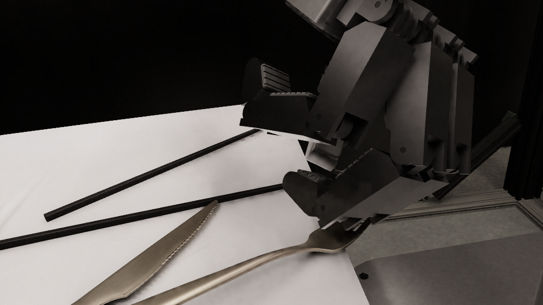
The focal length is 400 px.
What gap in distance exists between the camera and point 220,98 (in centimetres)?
145.6

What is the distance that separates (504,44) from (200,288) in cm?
161.9

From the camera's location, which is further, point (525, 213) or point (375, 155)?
point (525, 213)

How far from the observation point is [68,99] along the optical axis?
1.372m

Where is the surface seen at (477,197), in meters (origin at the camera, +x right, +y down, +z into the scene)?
(0.665, 0.146, 1.292)

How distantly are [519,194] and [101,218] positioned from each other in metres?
1.318

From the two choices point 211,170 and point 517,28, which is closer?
point 211,170

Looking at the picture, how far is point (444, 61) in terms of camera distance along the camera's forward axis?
0.622ft

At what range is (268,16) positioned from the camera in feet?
4.302

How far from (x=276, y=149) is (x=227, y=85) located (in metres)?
1.109

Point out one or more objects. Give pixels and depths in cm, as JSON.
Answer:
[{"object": "silver fork", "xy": [179, 295], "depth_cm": 18.7}, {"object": "black chopstick", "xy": [15, 241], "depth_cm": 27.0}, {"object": "silver table knife", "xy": [103, 294], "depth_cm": 21.7}]

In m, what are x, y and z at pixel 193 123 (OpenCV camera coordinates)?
(-0.087, -0.032, 0.447)

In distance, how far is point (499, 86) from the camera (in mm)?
1529

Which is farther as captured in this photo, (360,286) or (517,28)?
(517,28)

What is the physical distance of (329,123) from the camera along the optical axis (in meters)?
0.176

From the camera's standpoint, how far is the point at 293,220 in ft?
0.889

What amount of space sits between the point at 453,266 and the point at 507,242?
0.099 meters

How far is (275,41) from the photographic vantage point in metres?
1.351
